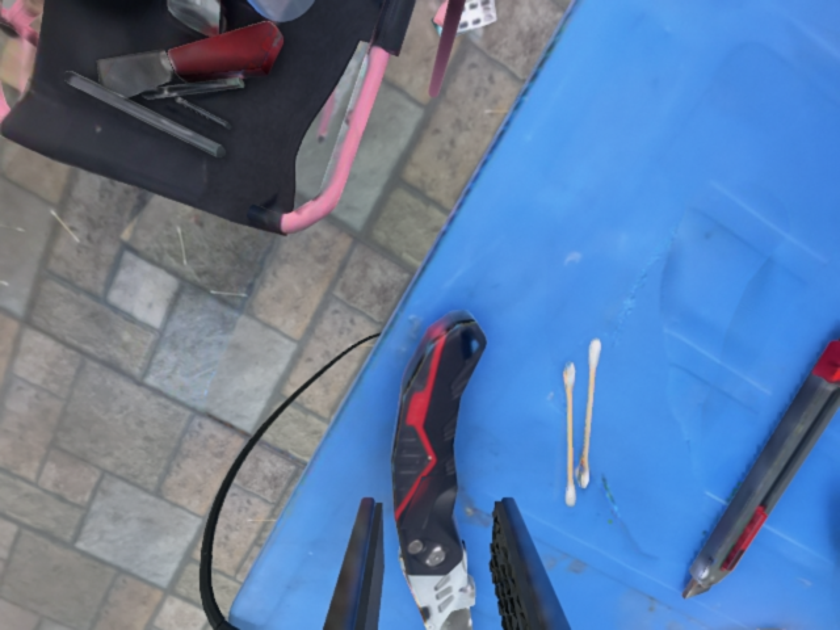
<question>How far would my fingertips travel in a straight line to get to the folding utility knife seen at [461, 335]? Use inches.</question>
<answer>2.5</answer>
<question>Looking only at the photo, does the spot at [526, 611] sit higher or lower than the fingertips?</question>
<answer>Lower.</answer>
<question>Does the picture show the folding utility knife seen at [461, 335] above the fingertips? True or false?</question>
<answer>True.</answer>
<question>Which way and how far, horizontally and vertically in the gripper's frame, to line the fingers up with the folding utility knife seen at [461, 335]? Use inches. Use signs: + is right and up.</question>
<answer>[0.4, 2.2]</answer>
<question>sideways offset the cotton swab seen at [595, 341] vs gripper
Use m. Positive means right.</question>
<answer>0.066</answer>
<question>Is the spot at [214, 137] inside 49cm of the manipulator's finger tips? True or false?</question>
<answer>True.</answer>
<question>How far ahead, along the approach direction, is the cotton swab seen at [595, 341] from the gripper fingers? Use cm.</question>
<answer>4.6</answer>
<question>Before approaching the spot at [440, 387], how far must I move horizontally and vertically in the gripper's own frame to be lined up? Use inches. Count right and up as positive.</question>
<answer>[0.1, 1.4]</answer>
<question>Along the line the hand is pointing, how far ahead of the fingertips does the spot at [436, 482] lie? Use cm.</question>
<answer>2.7</answer>
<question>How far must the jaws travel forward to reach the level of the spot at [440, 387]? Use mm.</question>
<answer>26</answer>
